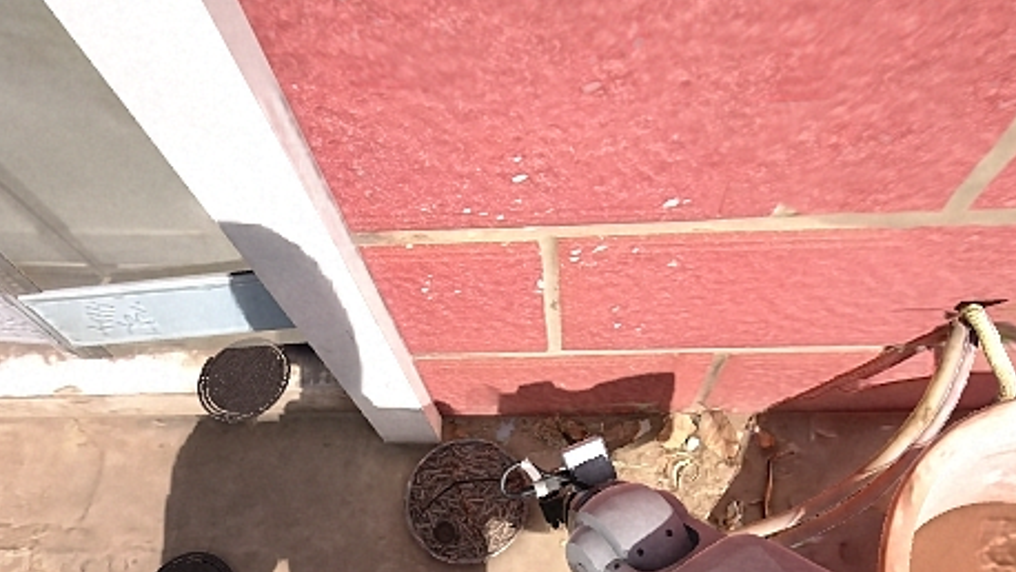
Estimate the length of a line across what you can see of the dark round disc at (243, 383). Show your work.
True size ≈ 12.3 cm
Edge pixels: (197, 387), (288, 380)
Apparent size = sqrt((288 - 197)^2 + (387 - 380)^2) = 91 px
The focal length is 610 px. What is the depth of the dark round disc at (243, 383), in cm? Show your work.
Distance from the camera = focal length * true size / apparent size = 610 * 12.3 / 91 = 82.5 cm
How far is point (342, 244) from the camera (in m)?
0.482
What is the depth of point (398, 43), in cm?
35.4
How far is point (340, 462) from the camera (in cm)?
84.2
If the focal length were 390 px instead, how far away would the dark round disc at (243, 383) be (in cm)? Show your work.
Distance from the camera = focal length * true size / apparent size = 390 * 12.3 / 91 = 52.7 cm
